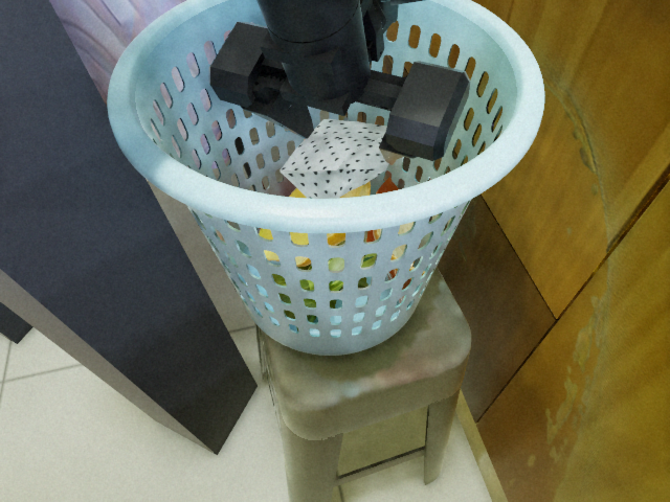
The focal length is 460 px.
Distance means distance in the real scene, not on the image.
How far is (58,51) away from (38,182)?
0.093 meters

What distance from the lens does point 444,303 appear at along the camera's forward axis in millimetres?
496

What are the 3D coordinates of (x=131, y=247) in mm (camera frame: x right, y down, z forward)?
(-198, -4, 452)

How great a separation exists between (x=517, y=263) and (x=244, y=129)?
0.308 metres

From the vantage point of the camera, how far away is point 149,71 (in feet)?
1.077

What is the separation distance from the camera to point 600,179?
0.342 metres

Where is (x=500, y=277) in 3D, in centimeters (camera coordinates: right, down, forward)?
(18.6, 3.0, 52.2)

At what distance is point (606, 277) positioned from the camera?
0.356 metres

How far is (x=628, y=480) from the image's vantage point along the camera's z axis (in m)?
0.378

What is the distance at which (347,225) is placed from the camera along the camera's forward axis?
9.04 inches

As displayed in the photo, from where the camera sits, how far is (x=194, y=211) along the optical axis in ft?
1.046

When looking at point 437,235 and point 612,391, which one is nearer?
point 437,235

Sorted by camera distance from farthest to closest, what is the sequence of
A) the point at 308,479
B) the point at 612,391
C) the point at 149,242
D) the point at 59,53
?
the point at 308,479, the point at 149,242, the point at 612,391, the point at 59,53

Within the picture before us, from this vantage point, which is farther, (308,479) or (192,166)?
(308,479)

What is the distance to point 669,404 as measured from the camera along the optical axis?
0.320m

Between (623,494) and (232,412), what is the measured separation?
2.037 feet

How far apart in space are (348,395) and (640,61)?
34.6 centimetres
